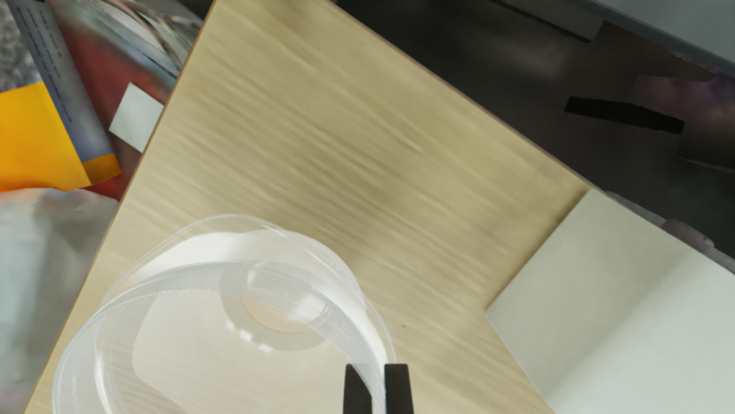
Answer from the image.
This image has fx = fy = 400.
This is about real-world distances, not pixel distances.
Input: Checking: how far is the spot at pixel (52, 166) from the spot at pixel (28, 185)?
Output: about 28 mm
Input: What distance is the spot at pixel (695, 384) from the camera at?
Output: about 140 mm
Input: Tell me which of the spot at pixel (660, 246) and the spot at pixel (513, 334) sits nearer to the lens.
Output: the spot at pixel (660, 246)
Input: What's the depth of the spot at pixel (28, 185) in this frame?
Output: about 315 mm
